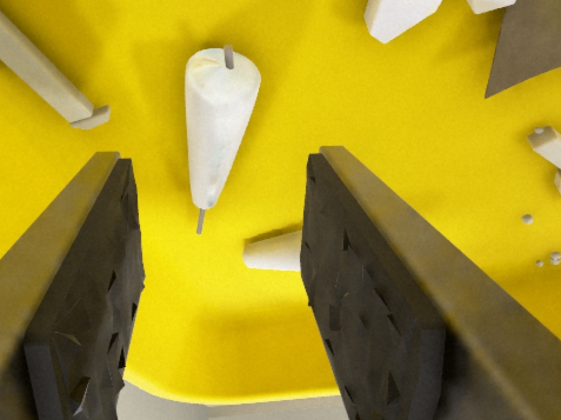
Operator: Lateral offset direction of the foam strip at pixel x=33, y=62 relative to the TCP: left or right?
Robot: My answer: left.
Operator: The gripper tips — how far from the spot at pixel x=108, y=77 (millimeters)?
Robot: My estimate: 51mm.
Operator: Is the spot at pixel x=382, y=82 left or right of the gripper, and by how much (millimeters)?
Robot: For the spot at pixel x=382, y=82: 40mm right.
